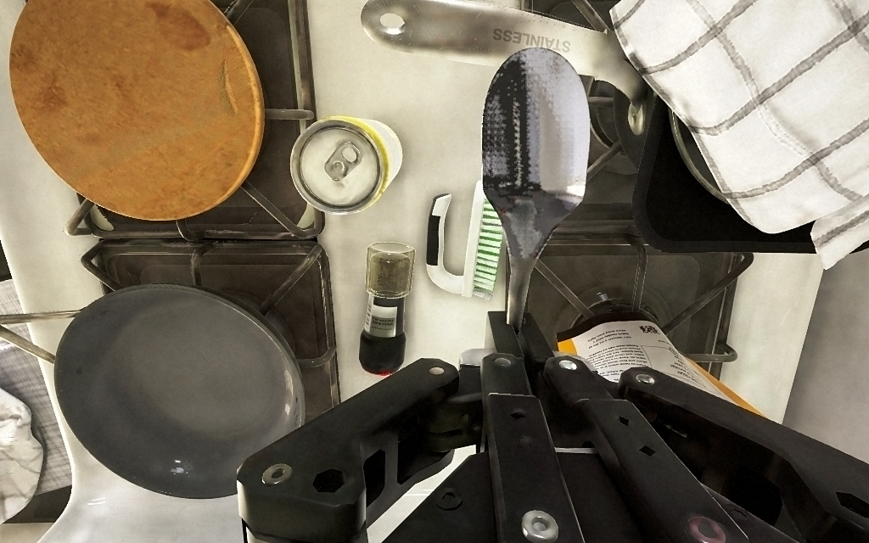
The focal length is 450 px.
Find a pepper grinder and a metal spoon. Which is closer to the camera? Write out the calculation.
Pepper grinder: at (375, 344), depth ~ 40.3 cm
Metal spoon: at (532, 120), depth ~ 13.2 cm
Comparison: 13.2 < 40.3
Closer: metal spoon
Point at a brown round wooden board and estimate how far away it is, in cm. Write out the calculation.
Position in the image: (182, 117)
Opposite edges: (16, 110), (264, 110)
Size in pixels = 264 - 16 = 248 px
True size ~ 18.4 cm
Depth = focal length * true size / size in pixels = 450 * 18.4 / 248 = 33.4 cm
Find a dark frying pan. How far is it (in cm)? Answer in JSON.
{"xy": [174, 403], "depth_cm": 42.1}
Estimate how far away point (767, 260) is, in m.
0.426
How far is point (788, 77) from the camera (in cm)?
20.9
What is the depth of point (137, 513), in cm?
46.9
